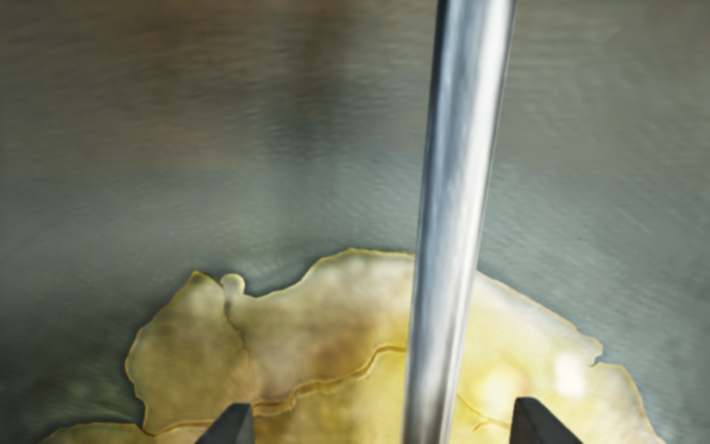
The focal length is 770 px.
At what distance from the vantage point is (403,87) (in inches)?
5.46

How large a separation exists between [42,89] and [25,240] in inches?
1.76

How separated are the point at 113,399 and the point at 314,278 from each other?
0.06 metres

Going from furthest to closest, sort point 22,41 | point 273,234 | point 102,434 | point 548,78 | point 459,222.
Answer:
point 102,434
point 273,234
point 548,78
point 22,41
point 459,222

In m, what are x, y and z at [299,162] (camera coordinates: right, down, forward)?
(-0.011, -0.012, 0.157)

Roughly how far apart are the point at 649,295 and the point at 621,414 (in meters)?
0.04

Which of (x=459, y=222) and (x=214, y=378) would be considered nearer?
(x=459, y=222)

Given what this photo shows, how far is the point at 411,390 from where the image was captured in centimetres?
10.2

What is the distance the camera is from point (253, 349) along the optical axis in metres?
0.19

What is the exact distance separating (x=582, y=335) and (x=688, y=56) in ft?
0.29

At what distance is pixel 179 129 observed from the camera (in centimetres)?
14.2

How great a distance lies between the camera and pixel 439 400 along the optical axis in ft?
0.34

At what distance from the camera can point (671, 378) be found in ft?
0.64

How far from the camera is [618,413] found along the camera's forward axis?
0.657ft

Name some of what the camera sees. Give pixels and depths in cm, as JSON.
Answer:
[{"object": "yellow food", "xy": [202, 362], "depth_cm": 19.0}, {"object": "metal spatula", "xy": [456, 62], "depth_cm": 7.0}]

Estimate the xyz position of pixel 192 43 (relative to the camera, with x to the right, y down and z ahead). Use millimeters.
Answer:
(-26, -28, 121)

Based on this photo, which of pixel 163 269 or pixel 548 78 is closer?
pixel 548 78

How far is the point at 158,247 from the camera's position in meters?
0.17
